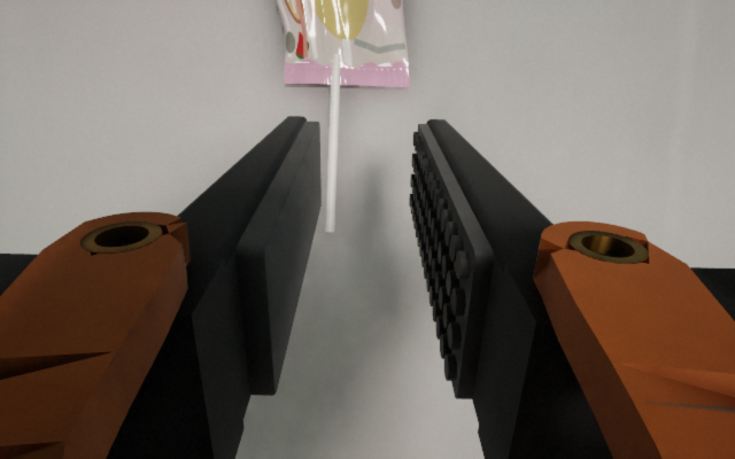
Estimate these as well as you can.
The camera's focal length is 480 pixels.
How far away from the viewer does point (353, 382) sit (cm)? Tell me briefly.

The distance from the camera to point (353, 382) is 16.8 cm.

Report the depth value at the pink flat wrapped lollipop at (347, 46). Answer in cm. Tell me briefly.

The distance between the lens and the pink flat wrapped lollipop at (347, 46) is 15.7 cm.

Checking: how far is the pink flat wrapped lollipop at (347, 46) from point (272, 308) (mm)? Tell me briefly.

The straight-line distance between the pink flat wrapped lollipop at (347, 46) and point (272, 308) is 124 mm.

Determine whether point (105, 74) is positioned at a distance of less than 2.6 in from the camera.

No

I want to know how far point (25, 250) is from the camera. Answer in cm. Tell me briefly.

Point (25, 250) appears at a camera distance of 16.5 cm.

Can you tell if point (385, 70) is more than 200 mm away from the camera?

No

